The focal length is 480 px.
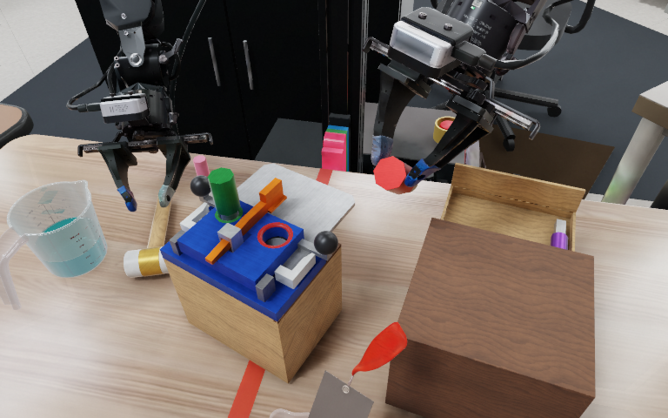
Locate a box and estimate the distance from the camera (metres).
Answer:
[224,308], 0.465 metres

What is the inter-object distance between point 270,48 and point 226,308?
3.248ft

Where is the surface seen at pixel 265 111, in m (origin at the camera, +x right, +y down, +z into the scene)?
(-0.204, -0.292, 1.442)

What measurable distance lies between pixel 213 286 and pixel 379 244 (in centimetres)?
25.5

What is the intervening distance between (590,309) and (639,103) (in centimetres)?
64.1

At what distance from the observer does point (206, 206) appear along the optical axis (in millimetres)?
491

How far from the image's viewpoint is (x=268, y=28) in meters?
1.26

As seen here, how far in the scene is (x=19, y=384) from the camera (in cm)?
50.0

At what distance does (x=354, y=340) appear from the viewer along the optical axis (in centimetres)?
53.1

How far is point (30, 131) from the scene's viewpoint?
87.1cm

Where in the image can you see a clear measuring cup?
(47,219)

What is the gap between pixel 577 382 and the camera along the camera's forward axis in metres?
0.36

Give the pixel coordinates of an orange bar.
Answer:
(271,200)

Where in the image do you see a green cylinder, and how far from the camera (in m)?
[220,182], 0.429 m

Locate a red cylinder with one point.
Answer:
[392, 172]

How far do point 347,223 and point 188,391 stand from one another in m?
0.29

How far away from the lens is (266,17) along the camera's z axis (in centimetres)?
124.1

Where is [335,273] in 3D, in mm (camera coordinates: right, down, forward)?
(1, 67, 497)

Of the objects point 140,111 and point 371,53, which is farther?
point 371,53

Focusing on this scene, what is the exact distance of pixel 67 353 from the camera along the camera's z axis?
1.725ft

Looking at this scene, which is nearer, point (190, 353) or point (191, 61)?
point (190, 353)

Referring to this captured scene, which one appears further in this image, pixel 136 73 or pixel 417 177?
pixel 136 73
